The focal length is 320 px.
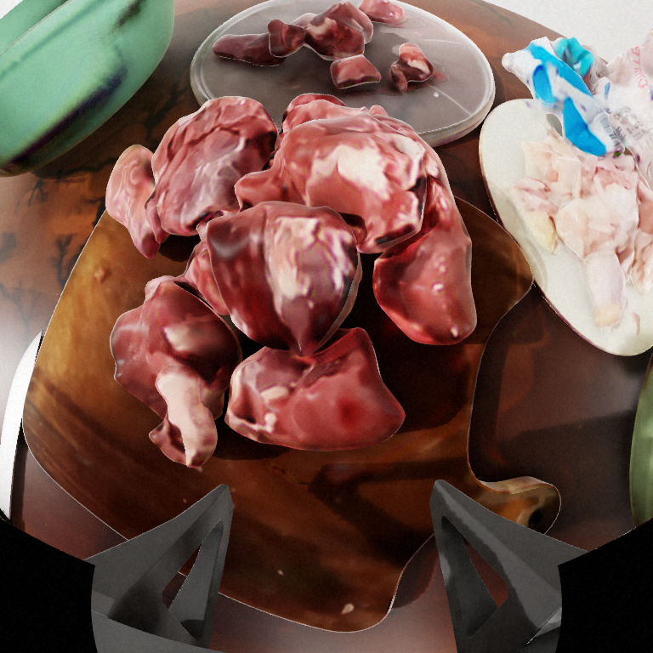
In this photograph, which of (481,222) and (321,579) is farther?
(481,222)

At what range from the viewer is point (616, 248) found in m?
0.15

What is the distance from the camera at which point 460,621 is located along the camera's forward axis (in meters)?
0.07

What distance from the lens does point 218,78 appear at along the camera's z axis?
20.4 centimetres

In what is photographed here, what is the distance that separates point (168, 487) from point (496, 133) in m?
0.32

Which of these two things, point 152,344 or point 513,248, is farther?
point 513,248

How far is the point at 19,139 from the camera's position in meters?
0.12

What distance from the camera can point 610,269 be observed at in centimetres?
15.9

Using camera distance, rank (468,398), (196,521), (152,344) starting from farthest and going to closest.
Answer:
(468,398), (152,344), (196,521)

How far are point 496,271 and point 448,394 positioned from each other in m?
0.07

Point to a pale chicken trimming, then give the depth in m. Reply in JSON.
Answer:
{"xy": [604, 292], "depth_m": 0.162}

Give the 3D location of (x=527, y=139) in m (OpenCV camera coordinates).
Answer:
(0.167, -0.155, 0.200)

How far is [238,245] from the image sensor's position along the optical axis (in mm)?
112

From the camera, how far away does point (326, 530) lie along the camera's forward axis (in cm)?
13.6

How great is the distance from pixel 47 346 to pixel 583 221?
353 mm

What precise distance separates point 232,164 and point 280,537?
0.18 m

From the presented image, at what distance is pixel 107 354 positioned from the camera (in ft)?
0.49

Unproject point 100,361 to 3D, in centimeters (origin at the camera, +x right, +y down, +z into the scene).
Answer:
(-12.5, 2.0, 14.8)
